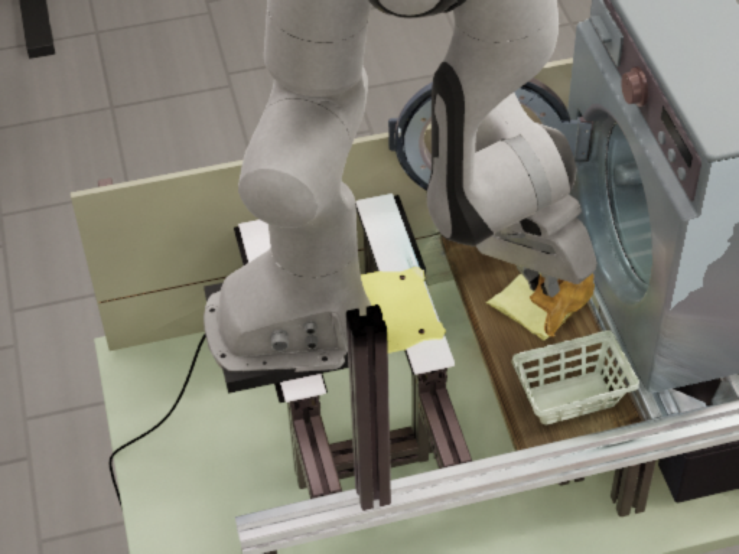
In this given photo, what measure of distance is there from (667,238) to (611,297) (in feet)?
0.919

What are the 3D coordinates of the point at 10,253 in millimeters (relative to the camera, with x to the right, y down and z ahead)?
(-827, -55, 3413)

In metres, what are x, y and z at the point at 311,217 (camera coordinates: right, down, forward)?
(-0.066, -0.067, 1.667)

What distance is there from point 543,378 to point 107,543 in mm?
1206

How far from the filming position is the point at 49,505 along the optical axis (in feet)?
9.714

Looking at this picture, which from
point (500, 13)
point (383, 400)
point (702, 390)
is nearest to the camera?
point (500, 13)

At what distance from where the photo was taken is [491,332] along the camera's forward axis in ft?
6.939

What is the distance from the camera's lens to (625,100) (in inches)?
72.03

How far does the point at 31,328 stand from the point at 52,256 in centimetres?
21.4

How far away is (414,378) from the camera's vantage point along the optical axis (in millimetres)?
2015

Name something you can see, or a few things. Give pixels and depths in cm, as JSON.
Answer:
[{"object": "orange cloth", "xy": [567, 302], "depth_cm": 196.9}, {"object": "white plastic basket", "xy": [563, 403], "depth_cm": 202.8}, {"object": "washing machine dial", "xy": [638, 97], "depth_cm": 180.5}, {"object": "washing machine soap drawer", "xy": [605, 28], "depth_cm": 188.9}]

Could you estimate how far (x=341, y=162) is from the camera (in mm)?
1695

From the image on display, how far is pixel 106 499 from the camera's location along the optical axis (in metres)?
2.967

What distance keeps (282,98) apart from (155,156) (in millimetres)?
1959

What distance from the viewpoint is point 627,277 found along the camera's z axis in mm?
2059

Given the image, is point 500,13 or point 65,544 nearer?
point 500,13

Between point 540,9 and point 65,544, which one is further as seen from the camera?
point 65,544

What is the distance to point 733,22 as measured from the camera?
1813 mm
